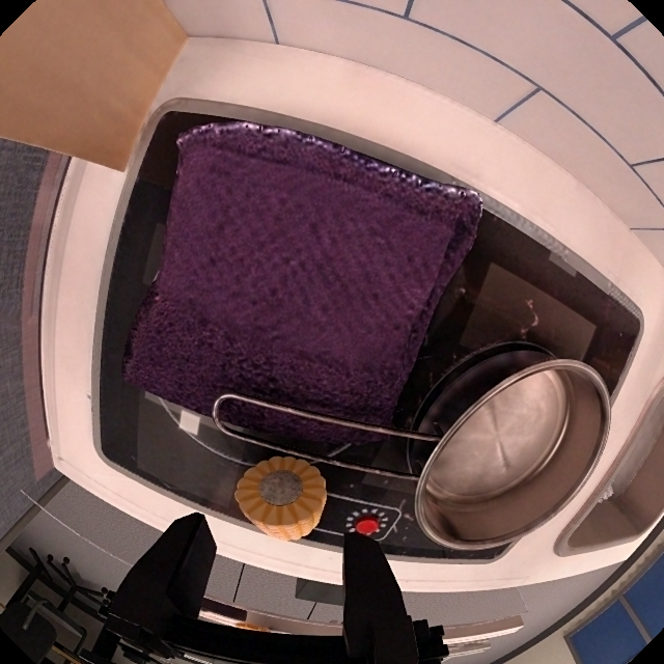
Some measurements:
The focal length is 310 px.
more remote of pixel (210, 210) and pixel (212, 424):
pixel (212, 424)
nearer the camera, the silver metal pot at (475, 485) or the toy corn at (275, 489):
the toy corn
viewer distance to the purple napkin at (323, 260):
9.2 centimetres
camera depth of pixel (199, 450):
12.9 centimetres
measured distance the silver metal pot at (475, 485) to pixel (199, 450):
13.9 centimetres
pixel (143, 575) z-depth:
5.7 centimetres
direct distance the toy corn at (275, 489)–the purple napkin at (323, 260):
8.8 centimetres
